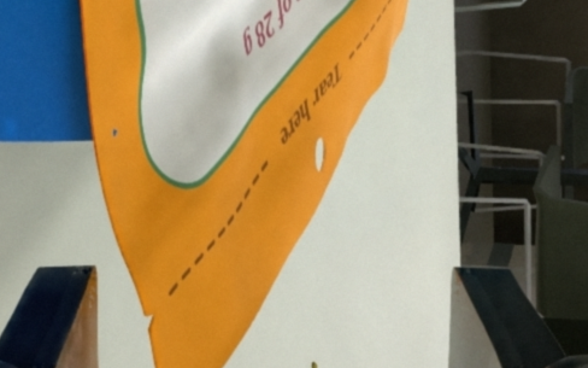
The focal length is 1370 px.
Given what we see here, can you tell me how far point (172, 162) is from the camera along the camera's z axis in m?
0.216

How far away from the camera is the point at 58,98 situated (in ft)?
0.636

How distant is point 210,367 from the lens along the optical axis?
0.740 ft

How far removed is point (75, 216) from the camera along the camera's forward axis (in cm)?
27.6

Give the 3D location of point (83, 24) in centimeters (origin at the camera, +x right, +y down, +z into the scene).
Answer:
(-2.8, -2.1, 18.4)

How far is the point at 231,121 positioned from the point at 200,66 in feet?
0.039

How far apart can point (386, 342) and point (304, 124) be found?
31.9cm

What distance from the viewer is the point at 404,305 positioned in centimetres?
60.3

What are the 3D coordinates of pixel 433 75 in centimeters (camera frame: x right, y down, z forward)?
(6.6, -5.1, 65.2)

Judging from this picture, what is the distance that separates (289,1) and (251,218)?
43 millimetres

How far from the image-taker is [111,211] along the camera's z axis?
0.651 ft

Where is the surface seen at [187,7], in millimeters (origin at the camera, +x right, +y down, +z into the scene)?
(-16, -26, 204)

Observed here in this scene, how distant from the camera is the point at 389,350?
57.6 centimetres

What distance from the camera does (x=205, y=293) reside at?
0.224 metres

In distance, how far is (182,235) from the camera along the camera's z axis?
0.216 meters
